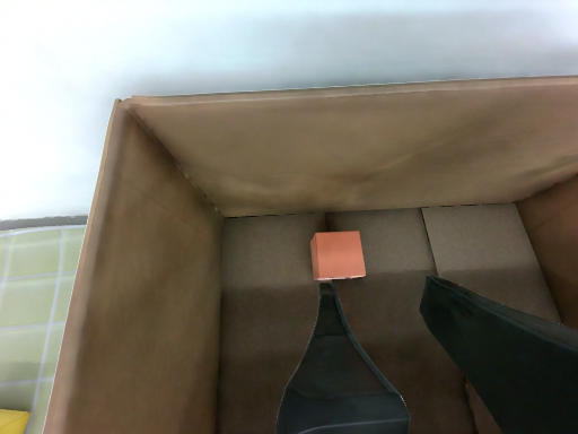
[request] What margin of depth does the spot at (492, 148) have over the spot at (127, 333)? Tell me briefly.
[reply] Around 6.0 cm, I think.
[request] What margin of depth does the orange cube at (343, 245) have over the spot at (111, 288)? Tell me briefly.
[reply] Around 10.2 cm, I think.
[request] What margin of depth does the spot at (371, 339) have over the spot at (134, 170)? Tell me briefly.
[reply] Around 10.3 cm, I think.
